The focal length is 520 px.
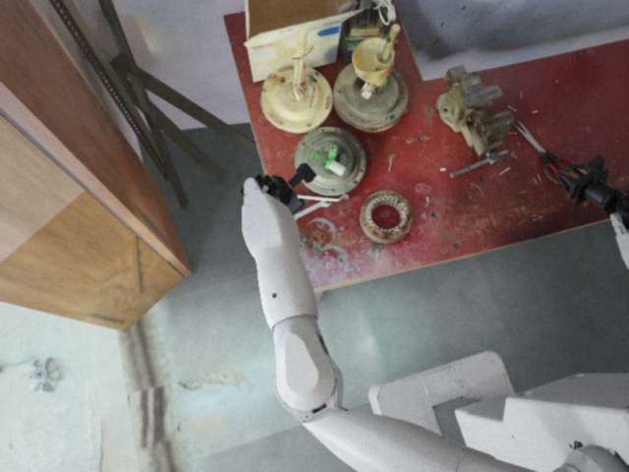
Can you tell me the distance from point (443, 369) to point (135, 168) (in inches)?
51.81

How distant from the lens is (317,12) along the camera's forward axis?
1647 millimetres

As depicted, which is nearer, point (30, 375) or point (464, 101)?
point (464, 101)

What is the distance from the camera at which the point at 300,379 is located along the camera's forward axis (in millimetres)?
900

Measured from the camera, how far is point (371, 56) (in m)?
1.411

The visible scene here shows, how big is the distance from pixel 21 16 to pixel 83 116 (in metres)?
0.260

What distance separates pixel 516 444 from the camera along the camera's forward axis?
1128 mm

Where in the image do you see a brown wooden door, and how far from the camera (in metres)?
(47, 90), 1.001 metres

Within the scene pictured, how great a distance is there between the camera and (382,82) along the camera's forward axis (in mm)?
1419

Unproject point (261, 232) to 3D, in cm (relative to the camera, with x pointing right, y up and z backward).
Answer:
(-10.7, 0.7, -105.7)

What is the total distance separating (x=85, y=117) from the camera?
4.175 feet

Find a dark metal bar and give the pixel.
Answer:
[121,36]

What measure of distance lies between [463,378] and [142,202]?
1.293m

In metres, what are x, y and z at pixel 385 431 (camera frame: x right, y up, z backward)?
(0.116, -0.317, -0.843)

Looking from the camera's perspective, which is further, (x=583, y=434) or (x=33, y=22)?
(x=33, y=22)

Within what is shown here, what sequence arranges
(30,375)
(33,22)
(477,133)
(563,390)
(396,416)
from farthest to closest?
1. (30,375)
2. (396,416)
3. (477,133)
4. (33,22)
5. (563,390)

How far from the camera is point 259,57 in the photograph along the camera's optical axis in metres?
1.470

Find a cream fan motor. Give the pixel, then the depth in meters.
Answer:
(282, 101), 1.474 meters

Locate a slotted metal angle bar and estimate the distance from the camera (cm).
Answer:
(98, 56), 160.9 cm

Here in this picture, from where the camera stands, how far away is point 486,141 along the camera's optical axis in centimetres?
143.1

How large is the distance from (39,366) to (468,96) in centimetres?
206.2

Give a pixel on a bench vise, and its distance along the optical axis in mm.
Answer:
[493,132], 1411 mm
